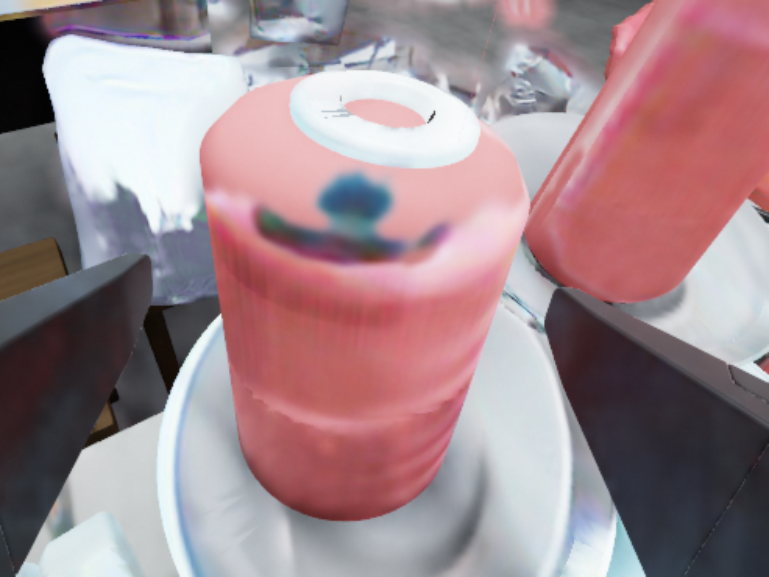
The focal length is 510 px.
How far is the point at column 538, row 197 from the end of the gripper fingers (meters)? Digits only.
0.12
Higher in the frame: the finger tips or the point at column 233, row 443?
the finger tips
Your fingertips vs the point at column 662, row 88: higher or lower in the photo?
lower
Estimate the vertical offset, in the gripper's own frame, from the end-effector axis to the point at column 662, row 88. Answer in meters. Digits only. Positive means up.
0.03
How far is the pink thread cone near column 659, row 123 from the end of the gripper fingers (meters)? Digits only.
0.11
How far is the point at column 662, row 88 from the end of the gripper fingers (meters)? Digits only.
0.12
